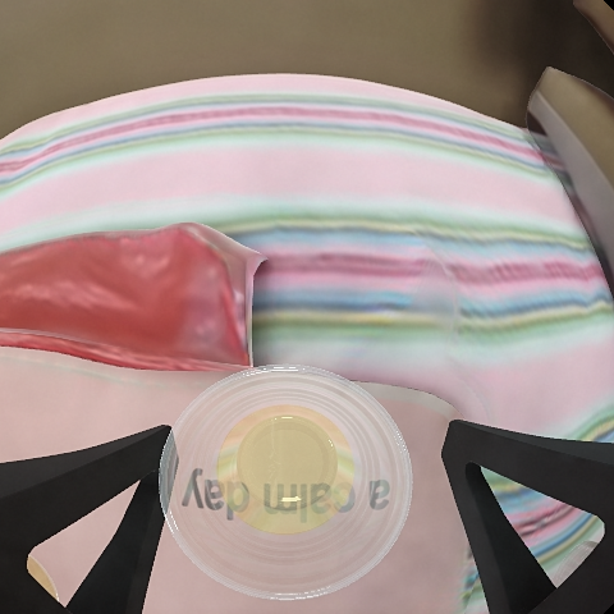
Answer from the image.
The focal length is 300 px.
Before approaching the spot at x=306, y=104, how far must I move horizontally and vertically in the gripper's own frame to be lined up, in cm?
0.9 cm right and 20.1 cm up
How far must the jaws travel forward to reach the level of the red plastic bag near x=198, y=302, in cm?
about 6.0 cm
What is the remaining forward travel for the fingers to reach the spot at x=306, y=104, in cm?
about 22.0 cm
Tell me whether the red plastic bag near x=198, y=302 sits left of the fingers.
yes
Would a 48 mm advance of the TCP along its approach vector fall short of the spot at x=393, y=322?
yes
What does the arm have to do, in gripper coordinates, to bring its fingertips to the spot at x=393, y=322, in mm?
48 mm right, 16 mm up and 80 mm forward
